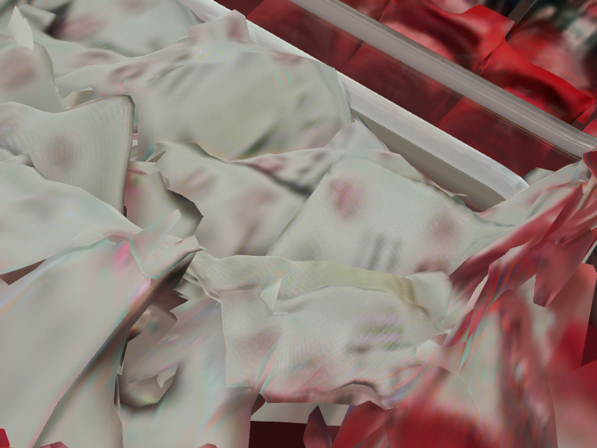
Say which is nearer to the lens: the spot at pixel (380, 140) or the spot at pixel (116, 300). -> The spot at pixel (116, 300) is closer.
From the camera's point of view, which is nearer: the spot at pixel (54, 60) or the spot at pixel (530, 94)? -> The spot at pixel (54, 60) sits closer.
If you measured straight from the white candy packet seen at (361, 330) to the spot at pixel (14, 401) with a ruler, what would you get, in centimetres? -> Roughly 8.8 cm in a straight line.
does the spot at pixel (176, 188) sit closer to the lens than the spot at pixel (14, 401) does
True or false? -> False.
In the actual world, the spot at pixel (329, 355) is how far from the spot at pixel (54, 60), in centimetres? -> Estimated: 14.4 cm.
Tell me the distance from the camera to the white candy packet seen at (361, 330). Report lengths in centimetres. -> Depth: 51.4 cm.
